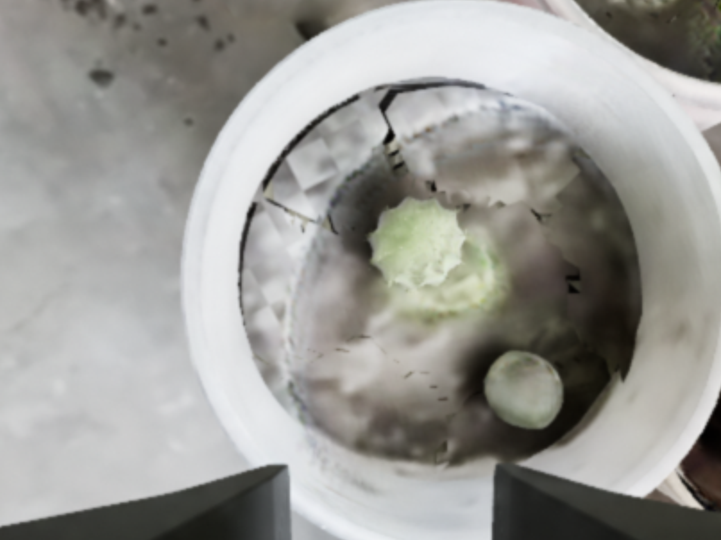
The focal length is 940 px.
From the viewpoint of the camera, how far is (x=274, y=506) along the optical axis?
0.106 meters

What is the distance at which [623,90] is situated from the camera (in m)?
0.188

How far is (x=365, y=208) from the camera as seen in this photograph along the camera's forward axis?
0.208 meters

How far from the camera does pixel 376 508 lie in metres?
0.194

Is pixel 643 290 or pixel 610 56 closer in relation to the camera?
pixel 610 56

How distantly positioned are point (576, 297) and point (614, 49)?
60mm

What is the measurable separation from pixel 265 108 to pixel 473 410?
86mm

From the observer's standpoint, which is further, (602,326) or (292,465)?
(602,326)

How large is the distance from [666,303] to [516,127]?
0.052 m

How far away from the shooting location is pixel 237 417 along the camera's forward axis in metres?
0.172

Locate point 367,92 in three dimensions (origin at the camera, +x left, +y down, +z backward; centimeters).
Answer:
(-0.2, -3.9, -20.7)

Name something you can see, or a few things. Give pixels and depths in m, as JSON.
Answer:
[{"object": "small pebble", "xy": [530, 399], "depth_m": 0.201}, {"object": "white pot", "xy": [585, 90], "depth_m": 0.199}]

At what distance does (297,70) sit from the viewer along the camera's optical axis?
172 mm

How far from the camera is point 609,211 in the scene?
215 millimetres

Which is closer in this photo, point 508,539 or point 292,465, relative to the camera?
point 508,539

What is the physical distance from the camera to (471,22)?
0.592ft

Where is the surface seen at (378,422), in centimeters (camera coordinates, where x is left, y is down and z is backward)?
(-0.4, 3.5, -21.3)

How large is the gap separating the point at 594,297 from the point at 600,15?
6.7 centimetres
